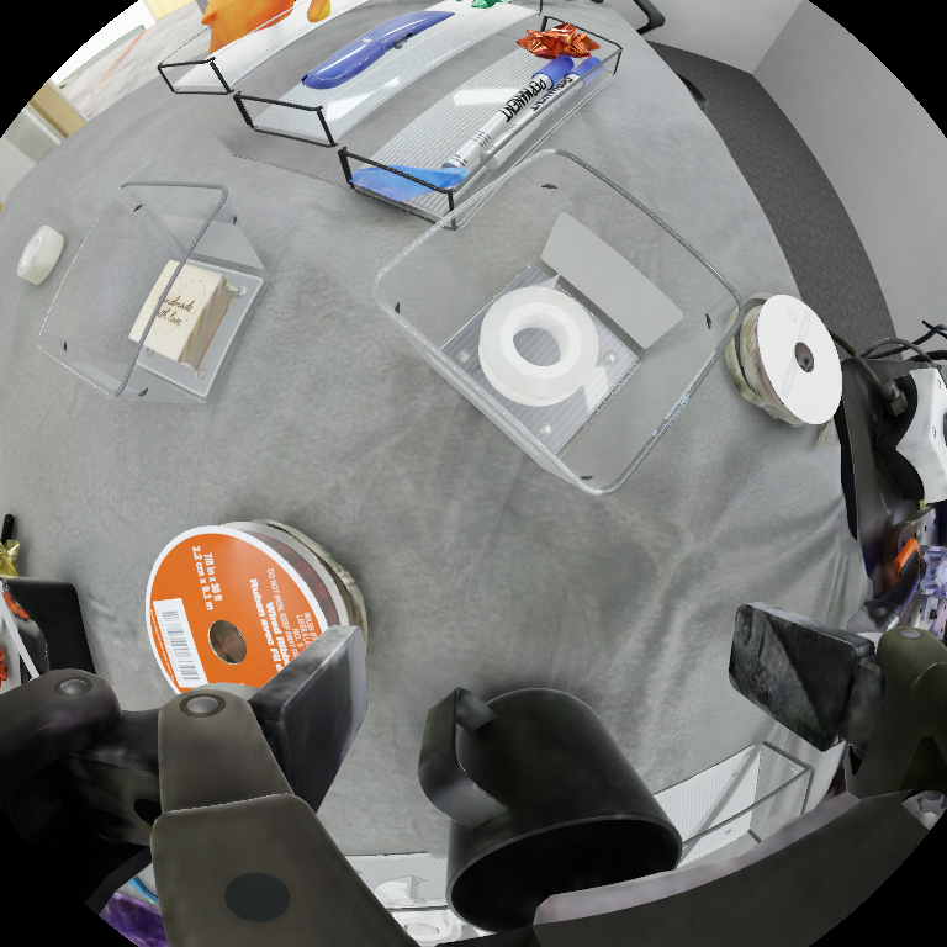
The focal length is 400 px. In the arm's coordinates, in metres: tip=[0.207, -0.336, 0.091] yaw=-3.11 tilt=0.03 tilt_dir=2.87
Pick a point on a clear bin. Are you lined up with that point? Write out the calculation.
Clear bin: pixel (96, 317)
Spot straight below the gripper: (509, 572)
Gap right in the picture ≈ -0.231 m
Gap up in the picture ≈ 0.133 m
Picture right, in the arm's axes = (cos(yaw), sin(yaw)) = (cos(-3.11), sin(-3.11)) = (-1.000, -0.032)
Picture up, in the arm's axes = (-sin(yaw), cos(yaw)) = (0.032, -1.000)
Move = gap right × picture right + gap up × picture up = -0.231 × (-1.000, -0.032) + 0.133 × (0.032, -1.000) = (0.235, -0.126) m
New position = tip + move = (0.207, -0.336) + (0.235, -0.126) = (0.442, -0.462) m
Distance to move = √(0.235² + (-0.126)²) = 0.267 m
Lined up (within 0.02 m)? 0.267 ≥ 0.02, so no
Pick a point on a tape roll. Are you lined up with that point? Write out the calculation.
Tape roll: pixel (567, 315)
Spot straight below the gripper: (509, 572)
Gap right in the picture ≈ 0.026 m
Gap up in the picture ≈ 0.118 m
Picture right, in the arm's axes = (cos(yaw), sin(yaw)) = (cos(-3.11), sin(-3.11)) = (-1.000, -0.032)
Picture up, in the arm's axes = (-sin(yaw), cos(yaw)) = (0.032, -1.000)
Move = gap right × picture right + gap up × picture up = 0.026 × (-1.000, -0.032) + 0.118 × (0.032, -1.000) = (-0.022, -0.119) m
New position = tip + move = (0.207, -0.336) + (-0.022, -0.119) = (0.185, -0.455) m
Distance to move = √((-0.022)² + (-0.119)²) = 0.121 m
Lined up (within 0.02 m)? 0.121 ≥ 0.02, so no
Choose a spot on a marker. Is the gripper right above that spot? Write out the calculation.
Marker: pixel (539, 81)
Spot straight below the gripper: (509, 572)
Gap right in the picture ≈ 0.028 m
Gap up in the picture ≈ 0.315 m
Picture right, in the arm's axes = (cos(yaw), sin(yaw)) = (cos(-3.11), sin(-3.11)) = (-1.000, -0.032)
Picture up, in the arm's axes = (-sin(yaw), cos(yaw)) = (0.032, -1.000)
Move = gap right × picture right + gap up × picture up = 0.028 × (-1.000, -0.032) + 0.315 × (0.032, -1.000) = (-0.018, -0.316) m
New position = tip + move = (0.207, -0.336) + (-0.018, -0.316) = (0.189, -0.652) m
Distance to move = √((-0.018)² + (-0.316)²) = 0.317 m
Lined up (within 0.02 m)? 0.317 ≥ 0.02, so no
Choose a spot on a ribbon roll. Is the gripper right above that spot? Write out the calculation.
Ribbon roll: pixel (771, 331)
Spot straight below the gripper: (509, 572)
Gap right in the picture ≈ 0.155 m
Gap up in the picture ≈ 0.128 m
Picture right, in the arm's axes = (cos(yaw), sin(yaw)) = (cos(-3.11), sin(-3.11)) = (-1.000, -0.032)
Picture up, in the arm's axes = (-sin(yaw), cos(yaw)) = (0.032, -1.000)
Move = gap right × picture right + gap up × picture up = 0.155 × (-1.000, -0.032) + 0.128 × (0.032, -1.000) = (-0.151, -0.133) m
New position = tip + move = (0.207, -0.336) + (-0.151, -0.133) = (0.056, -0.469) m
Distance to move = √((-0.151)² + (-0.133)²) = 0.201 m
Lined up (within 0.02 m)? 0.201 ≥ 0.02, so no
